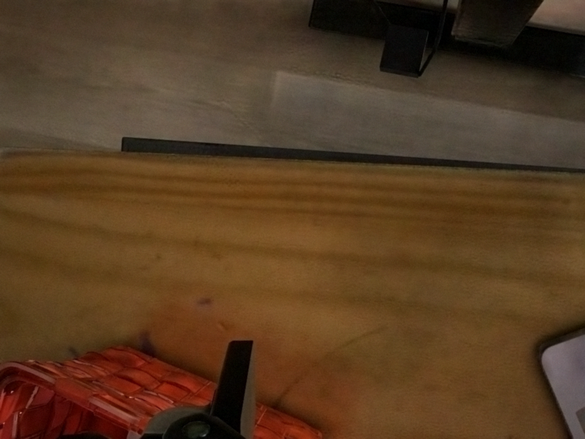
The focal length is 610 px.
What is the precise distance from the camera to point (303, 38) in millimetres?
1232

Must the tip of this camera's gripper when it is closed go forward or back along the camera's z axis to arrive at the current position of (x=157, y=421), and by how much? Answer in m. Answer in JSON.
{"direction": "back", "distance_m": 0.046}

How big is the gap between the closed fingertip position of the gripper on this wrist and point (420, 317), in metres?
0.109

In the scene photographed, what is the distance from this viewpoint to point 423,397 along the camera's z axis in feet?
0.901

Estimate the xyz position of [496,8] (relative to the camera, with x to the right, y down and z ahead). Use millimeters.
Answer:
(289, -298, 869)

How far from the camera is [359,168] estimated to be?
276 millimetres

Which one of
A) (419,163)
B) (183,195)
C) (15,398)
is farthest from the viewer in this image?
(419,163)

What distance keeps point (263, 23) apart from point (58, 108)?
1.574 ft

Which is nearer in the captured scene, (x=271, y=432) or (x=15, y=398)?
(x=15, y=398)

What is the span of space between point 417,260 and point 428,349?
0.040 meters

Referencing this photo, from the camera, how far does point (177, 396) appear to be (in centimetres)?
25.9

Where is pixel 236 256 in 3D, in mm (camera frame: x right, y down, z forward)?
(-26, 17, 287)

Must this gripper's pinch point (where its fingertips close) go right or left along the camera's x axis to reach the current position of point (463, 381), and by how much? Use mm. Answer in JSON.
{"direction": "right", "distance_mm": 42}

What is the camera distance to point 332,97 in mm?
1226

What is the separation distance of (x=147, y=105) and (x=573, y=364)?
1.159m

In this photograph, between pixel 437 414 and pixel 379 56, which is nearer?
pixel 437 414

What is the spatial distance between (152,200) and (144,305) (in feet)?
0.167

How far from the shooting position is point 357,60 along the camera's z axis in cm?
121.5

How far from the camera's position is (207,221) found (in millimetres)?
289

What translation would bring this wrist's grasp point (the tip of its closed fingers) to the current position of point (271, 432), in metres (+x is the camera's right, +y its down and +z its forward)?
(-0.043, 0.053, 0.091)

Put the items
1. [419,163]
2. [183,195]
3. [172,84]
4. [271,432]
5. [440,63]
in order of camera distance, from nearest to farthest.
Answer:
[271,432], [183,195], [419,163], [440,63], [172,84]

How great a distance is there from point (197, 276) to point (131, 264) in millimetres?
34

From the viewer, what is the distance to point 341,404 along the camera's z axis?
0.281m

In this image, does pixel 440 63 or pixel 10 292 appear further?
pixel 440 63

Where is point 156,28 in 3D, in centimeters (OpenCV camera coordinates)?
(-28.4, -39.8, 128.3)

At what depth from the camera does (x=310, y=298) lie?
0.282m

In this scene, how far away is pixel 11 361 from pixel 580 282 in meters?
0.228
